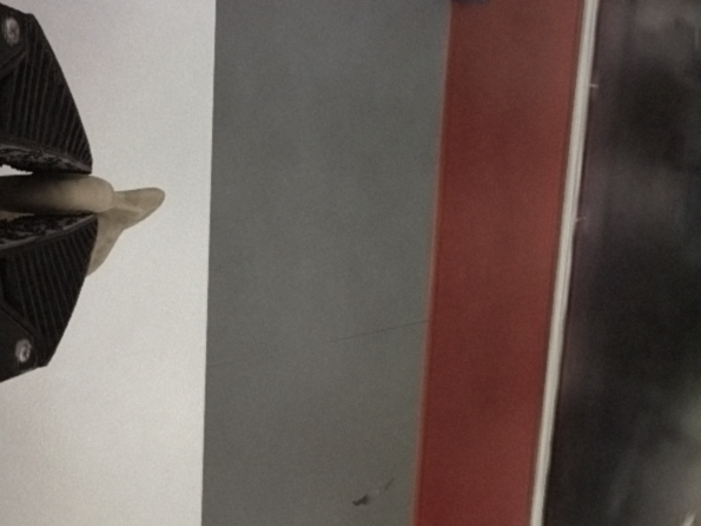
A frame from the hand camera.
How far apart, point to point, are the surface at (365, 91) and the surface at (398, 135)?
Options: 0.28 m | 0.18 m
0.18 m
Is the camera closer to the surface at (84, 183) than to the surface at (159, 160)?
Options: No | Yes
Yes
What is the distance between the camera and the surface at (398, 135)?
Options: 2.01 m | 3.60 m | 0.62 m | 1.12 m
2.01 m
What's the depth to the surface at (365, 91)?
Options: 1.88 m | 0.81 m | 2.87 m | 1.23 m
1.88 m
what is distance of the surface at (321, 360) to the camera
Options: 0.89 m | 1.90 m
1.90 m
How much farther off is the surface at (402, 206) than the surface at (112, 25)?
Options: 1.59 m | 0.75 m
1.59 m
